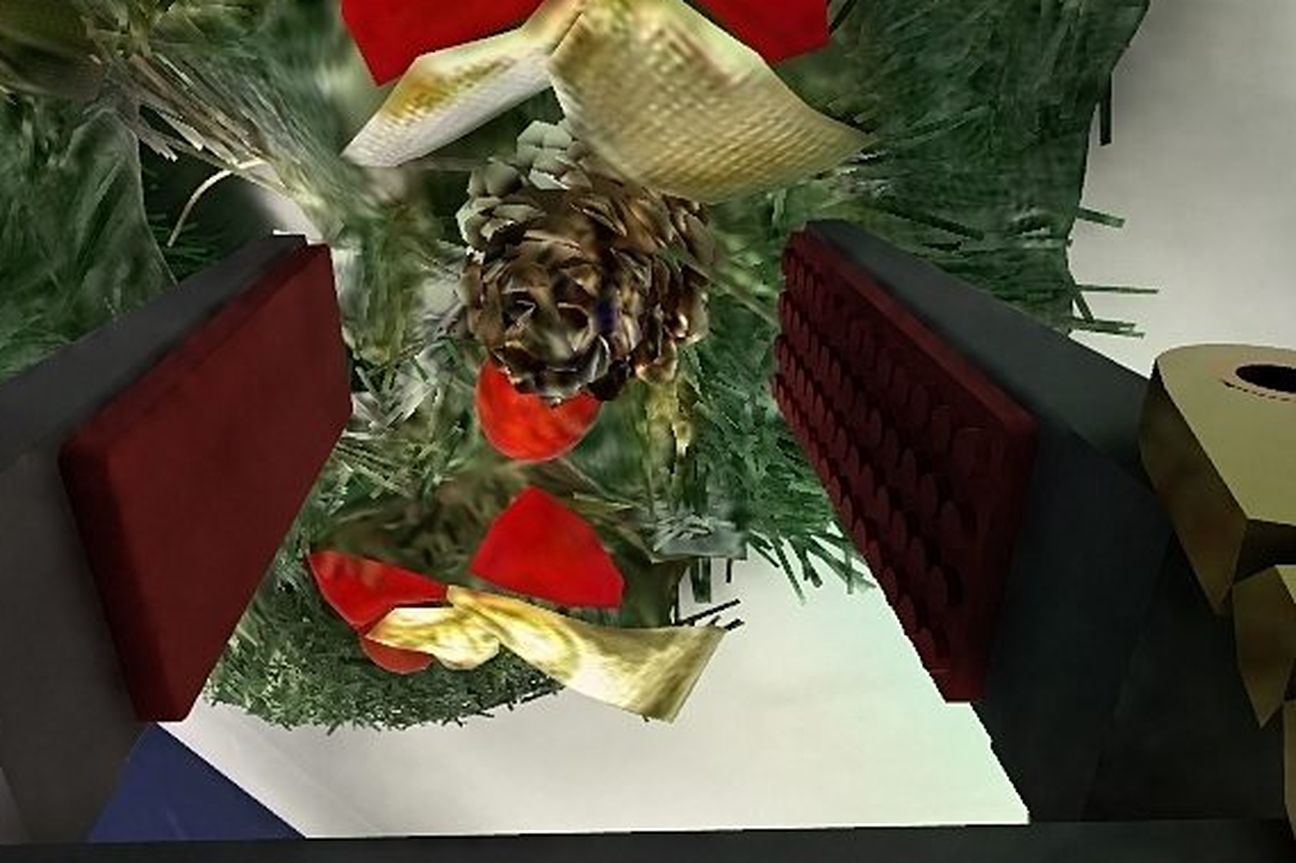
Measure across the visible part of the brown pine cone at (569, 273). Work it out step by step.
Actual span ≈ 3.9 cm
Edges: (462, 207), (687, 345)
Apparent span = sqrt((687 - 462)^2 + (345 - 207)^2) = 264 px
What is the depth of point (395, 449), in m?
0.180
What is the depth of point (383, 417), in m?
0.173
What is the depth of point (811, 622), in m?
0.250
